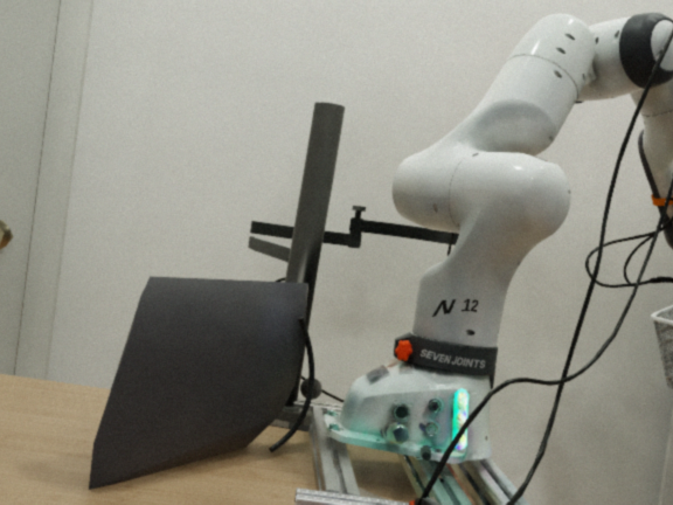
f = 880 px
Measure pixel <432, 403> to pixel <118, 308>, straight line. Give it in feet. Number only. 3.3
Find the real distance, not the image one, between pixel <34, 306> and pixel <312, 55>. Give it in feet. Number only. 2.7
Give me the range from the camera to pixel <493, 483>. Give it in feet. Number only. 3.5
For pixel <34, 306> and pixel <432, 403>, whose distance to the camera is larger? pixel <34, 306>
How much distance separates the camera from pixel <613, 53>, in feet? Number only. 4.1
